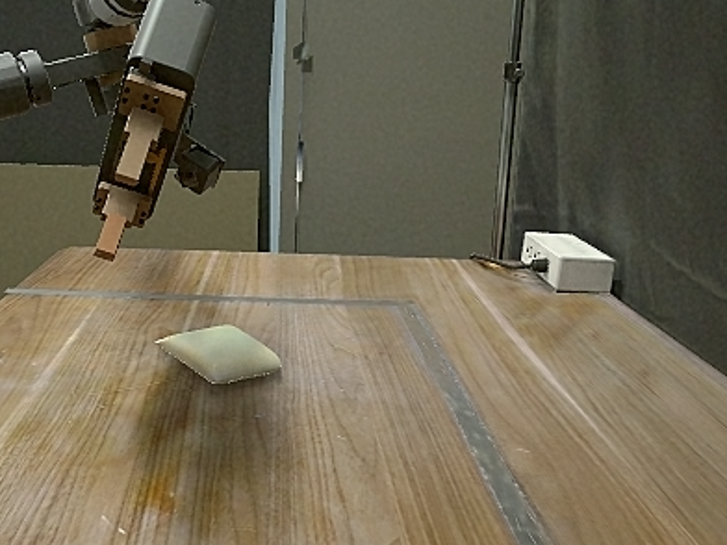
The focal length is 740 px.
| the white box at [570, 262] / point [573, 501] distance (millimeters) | 488 |
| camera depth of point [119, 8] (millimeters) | 700 |
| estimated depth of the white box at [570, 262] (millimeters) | 951 |
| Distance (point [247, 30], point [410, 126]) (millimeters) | 561 |
